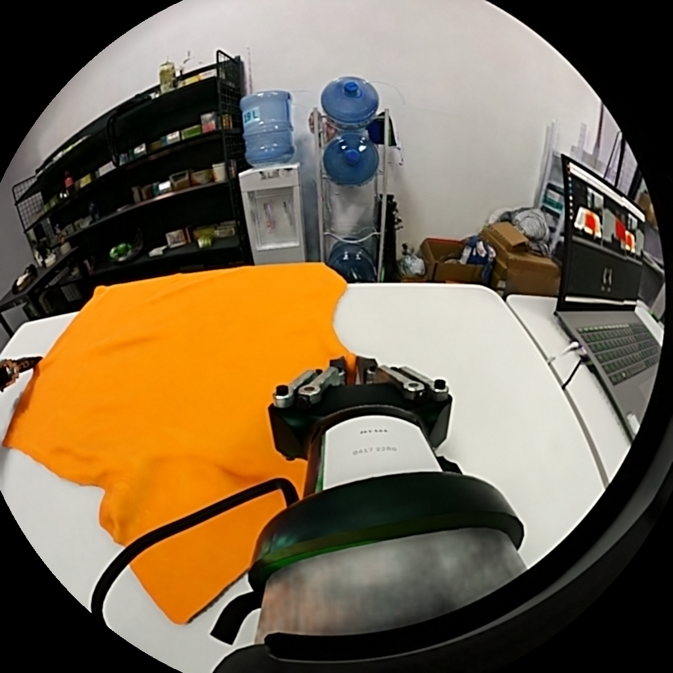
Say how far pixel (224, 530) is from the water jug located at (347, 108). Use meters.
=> 1.311 meters.
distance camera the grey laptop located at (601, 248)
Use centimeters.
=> 24.1 centimeters.
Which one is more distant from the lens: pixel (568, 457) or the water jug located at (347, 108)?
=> The water jug located at (347, 108).
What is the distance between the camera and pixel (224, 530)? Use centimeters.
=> 13.0 centimeters.
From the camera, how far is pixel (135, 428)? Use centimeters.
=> 17.9 centimeters.
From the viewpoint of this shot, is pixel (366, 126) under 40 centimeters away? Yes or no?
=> No.
